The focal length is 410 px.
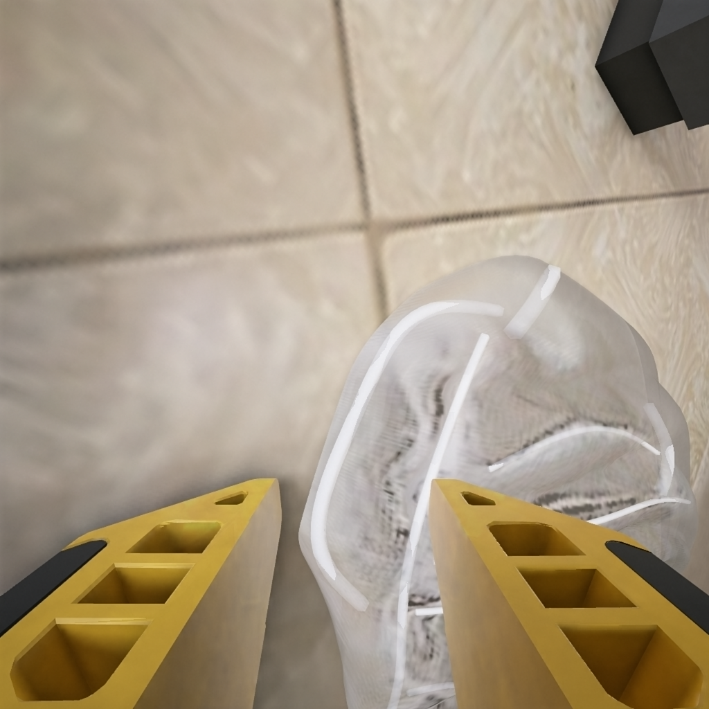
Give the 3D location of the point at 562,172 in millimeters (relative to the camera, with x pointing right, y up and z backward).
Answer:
(75, 65, -149)

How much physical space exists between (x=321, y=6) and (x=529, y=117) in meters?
0.078

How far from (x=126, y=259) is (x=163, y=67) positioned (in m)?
0.037

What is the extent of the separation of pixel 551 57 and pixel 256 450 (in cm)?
15.7

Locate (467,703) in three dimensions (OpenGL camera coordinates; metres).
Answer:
(0.019, -0.058, -0.069)

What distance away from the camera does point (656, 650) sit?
0.151ft

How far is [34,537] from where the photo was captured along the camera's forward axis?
0.073 m

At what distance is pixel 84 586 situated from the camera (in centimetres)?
5.3

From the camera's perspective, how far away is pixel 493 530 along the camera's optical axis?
0.070 meters

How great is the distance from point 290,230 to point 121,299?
38 mm

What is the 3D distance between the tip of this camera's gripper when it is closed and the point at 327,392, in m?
0.026

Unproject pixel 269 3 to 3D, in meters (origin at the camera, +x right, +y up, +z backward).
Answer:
(-0.018, 0.073, -0.087)

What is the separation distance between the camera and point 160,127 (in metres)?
0.078

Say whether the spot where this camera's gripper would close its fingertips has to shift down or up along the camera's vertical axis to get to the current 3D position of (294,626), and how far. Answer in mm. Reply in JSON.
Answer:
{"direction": "down", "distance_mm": 37}

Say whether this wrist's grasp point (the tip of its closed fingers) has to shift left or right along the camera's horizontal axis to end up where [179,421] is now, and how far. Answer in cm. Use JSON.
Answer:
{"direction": "left", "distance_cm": 3.6}

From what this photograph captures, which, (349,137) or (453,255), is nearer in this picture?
(349,137)

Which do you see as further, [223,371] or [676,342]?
[676,342]

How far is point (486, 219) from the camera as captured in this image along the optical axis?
0.129 m

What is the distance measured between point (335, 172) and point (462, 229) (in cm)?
4.5

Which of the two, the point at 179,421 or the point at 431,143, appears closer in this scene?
the point at 179,421

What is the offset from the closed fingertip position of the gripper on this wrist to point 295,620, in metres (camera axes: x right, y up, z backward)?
(-0.015, -0.036, -0.012)

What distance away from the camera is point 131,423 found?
8.0 cm

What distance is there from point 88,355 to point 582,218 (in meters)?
0.168

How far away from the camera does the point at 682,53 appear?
13.5cm

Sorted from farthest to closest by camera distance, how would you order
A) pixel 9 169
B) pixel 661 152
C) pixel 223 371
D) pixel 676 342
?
pixel 676 342, pixel 661 152, pixel 223 371, pixel 9 169

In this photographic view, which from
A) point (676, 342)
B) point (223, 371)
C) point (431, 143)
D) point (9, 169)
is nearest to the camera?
point (9, 169)

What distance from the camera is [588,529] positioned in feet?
0.219
